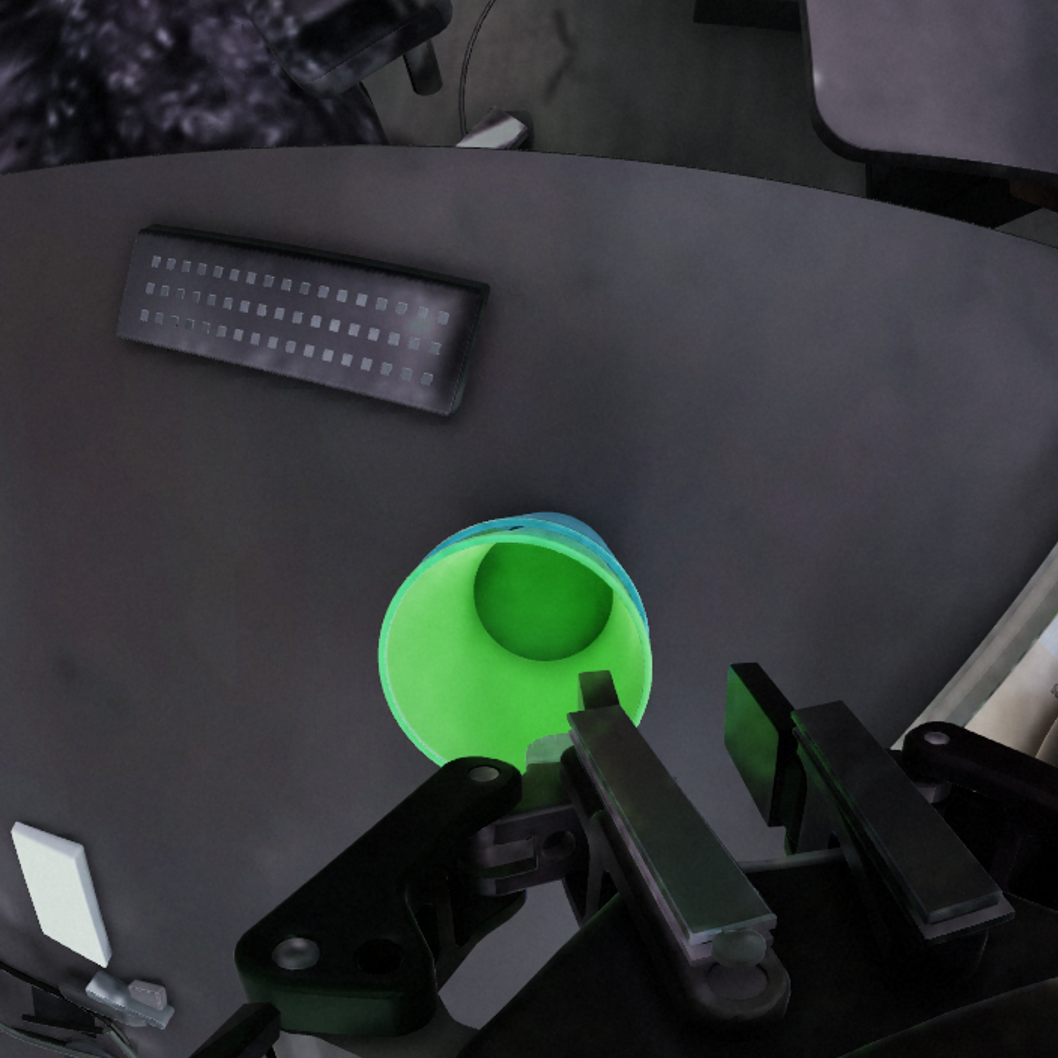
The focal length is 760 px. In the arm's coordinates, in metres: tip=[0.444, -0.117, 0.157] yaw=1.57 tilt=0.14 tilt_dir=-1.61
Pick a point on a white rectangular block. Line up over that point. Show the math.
White rectangular block: pixel (68, 867)
Spot straight below the gripper: (651, 565)
Offset right in the image ≈ -0.338 m
Offset up in the image ≈ -0.193 m
Image right, in the arm's axes = (cos(yaw), sin(yaw)) = (cos(1.57), sin(1.57)) = (0.001, 1.000)
Image up, in the arm's axes = (-sin(yaw), cos(yaw)) = (-1.000, 0.001)
Move = offset right * image right + offset up * image up = -0.338 * (0.001, 1.000) + (-0.193) * (-1.000, 0.001) = (0.193, -0.338) m
Target = tip + move = (0.444, -0.117) + (0.193, -0.338) = (0.637, -0.455) m
Length of the move = sqrt(0.193^2 + (-0.338)^2) = 0.389 m
Lined up before the move (within 0.02 m)? 0.389 >= 0.02, so no
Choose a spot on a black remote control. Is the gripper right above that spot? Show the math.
Black remote control: pixel (334, 326)
Spot straight below the gripper: (651, 565)
Offset right in the image ≈ -0.125 m
Offset up in the image ≈ 0.101 m
Image right, in the arm's axes = (cos(yaw), sin(yaw)) = (cos(1.57), sin(1.57)) = (0.001, 1.000)
Image up, in the arm's axes = (-sin(yaw), cos(yaw)) = (-1.000, 0.001)
Move = offset right * image right + offset up * image up = -0.125 * (0.001, 1.000) + 0.101 * (-1.000, 0.001) = (-0.101, -0.125) m
Target = tip + move = (0.444, -0.117) + (-0.101, -0.125) = (0.343, -0.242) m
Length of the move = sqrt((-0.101)^2 + (-0.125)^2) = 0.161 m
Lined up (within 0.02 m)? 0.161 >= 0.02, so no
